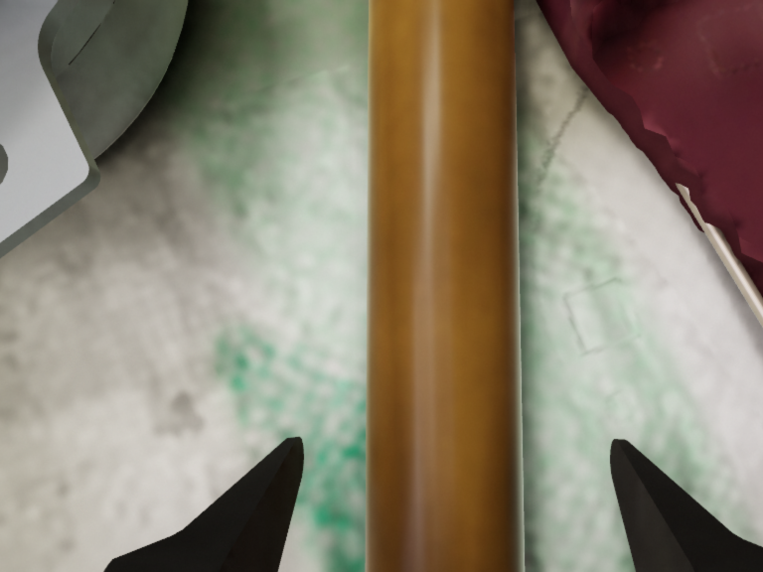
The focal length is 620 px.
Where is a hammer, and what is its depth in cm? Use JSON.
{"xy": [421, 298], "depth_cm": 9.3}
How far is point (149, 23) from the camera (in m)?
0.108
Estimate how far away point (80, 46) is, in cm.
8.8
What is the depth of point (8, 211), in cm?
7.5
